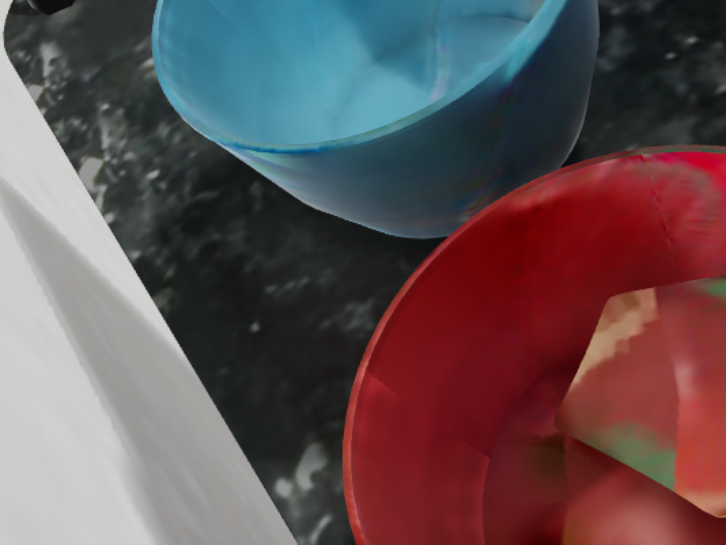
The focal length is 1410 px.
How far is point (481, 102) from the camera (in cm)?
28.6
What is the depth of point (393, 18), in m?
0.38
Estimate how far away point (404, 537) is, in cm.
27.1
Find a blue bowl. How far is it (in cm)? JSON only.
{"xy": [307, 57], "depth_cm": 37.6}
